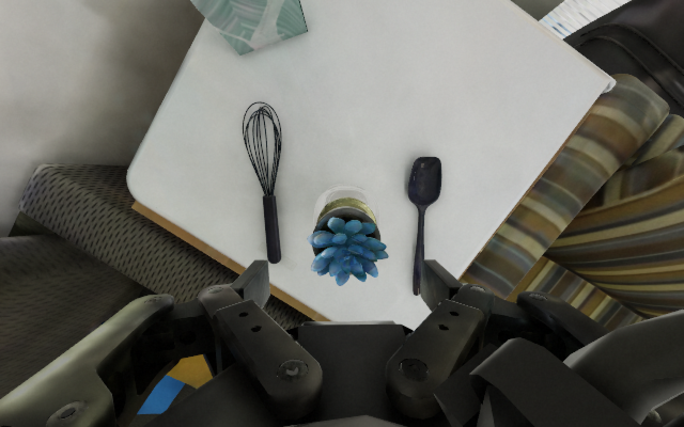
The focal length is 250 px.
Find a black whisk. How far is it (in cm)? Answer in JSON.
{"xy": [273, 239], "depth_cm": 42.2}
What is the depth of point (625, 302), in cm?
67.0
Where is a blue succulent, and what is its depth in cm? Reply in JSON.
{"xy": [342, 246], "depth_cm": 20.4}
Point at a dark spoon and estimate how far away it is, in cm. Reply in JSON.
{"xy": [422, 180], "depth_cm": 42.4}
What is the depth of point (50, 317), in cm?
48.1
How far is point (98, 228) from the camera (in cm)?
50.0
